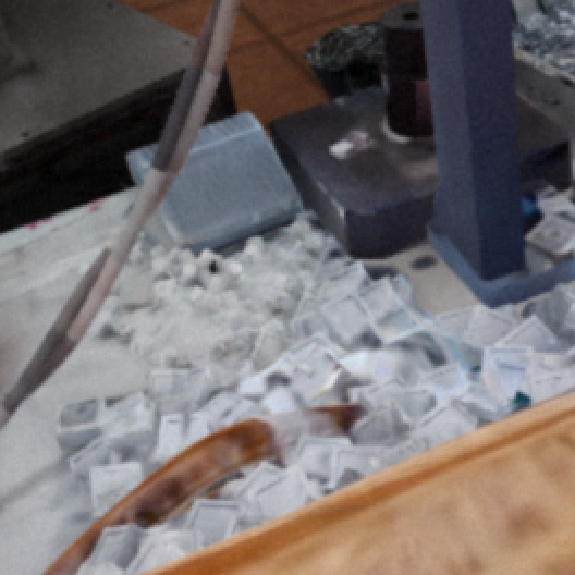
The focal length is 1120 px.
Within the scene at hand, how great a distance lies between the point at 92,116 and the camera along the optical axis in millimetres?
1287

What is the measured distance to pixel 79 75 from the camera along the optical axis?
1367 mm

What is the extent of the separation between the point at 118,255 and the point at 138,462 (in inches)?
4.14

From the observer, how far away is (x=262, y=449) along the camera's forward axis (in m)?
0.429

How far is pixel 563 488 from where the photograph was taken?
29.3cm

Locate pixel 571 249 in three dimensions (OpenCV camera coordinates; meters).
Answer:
(0.130, -0.017, 0.503)

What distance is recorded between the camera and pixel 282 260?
1.803 ft

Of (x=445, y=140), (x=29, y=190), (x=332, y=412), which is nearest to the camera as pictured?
(x=332, y=412)

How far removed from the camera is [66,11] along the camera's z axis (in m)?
1.541

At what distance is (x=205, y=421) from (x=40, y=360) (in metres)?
0.083

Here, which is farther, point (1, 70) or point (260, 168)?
point (1, 70)

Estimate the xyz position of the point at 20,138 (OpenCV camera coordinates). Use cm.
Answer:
(-29.4, -16.5, 126.0)

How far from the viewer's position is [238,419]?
454 millimetres

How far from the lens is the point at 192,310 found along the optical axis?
0.531 metres

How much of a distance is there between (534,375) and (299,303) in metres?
0.143

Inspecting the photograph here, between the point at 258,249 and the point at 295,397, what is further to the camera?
the point at 258,249

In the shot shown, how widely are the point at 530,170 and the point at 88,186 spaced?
1.012 meters

